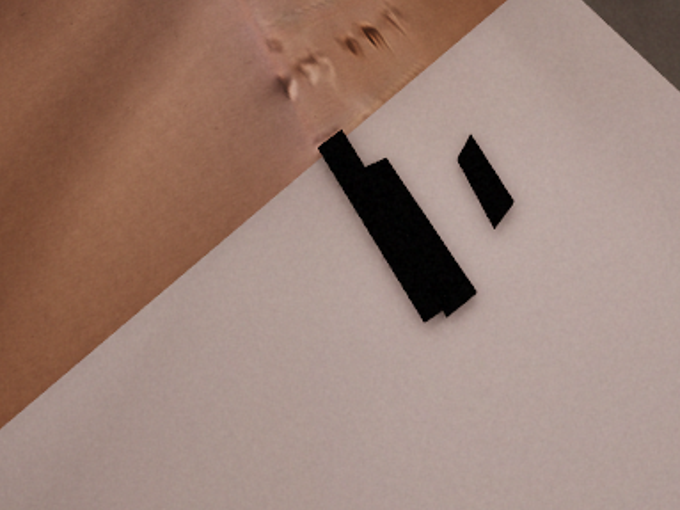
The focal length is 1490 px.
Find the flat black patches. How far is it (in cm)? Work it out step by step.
Position in the image: (380, 207)
Endpoints: (335, 134), (454, 312)
Size in the image = sqrt((454 - 335)^2 + (312 - 134)^2) = 214 px
True size ≈ 19.9 cm
Distance from the camera = focal length * true size / size in the image = 1490 * 19.9 / 214 = 138.6 cm
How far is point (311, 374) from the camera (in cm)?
129.7
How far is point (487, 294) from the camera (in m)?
1.328
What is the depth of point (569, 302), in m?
1.330
